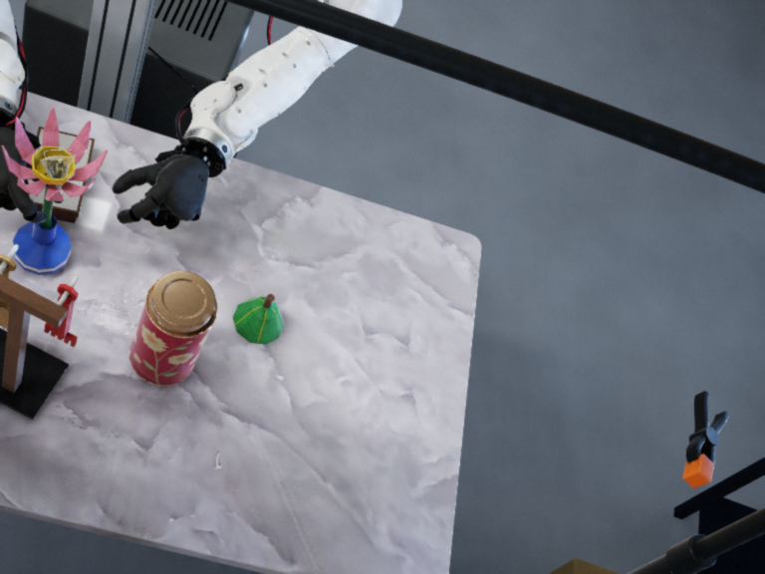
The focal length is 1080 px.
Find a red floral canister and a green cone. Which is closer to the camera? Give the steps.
Red floral canister: pixel (172, 353), depth ≈ 155.9 cm
Green cone: pixel (259, 321), depth ≈ 171.8 cm
Depths: 155.9 < 171.8
Closer to the camera: red floral canister
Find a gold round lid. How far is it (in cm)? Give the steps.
Pixel: (195, 305)
Opposite edges: (150, 301), (216, 301)
Apparent size = 216 - 150 = 66 px
Physical size ≈ 9.2 cm
Depth = focal length * physical size / apparent size = 1080 * 9.2 / 66 = 150.5 cm
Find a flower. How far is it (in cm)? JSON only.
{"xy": [51, 130], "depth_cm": 152.0}
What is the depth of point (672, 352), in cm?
300.8
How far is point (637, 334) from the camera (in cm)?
299.8
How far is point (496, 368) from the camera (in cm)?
278.4
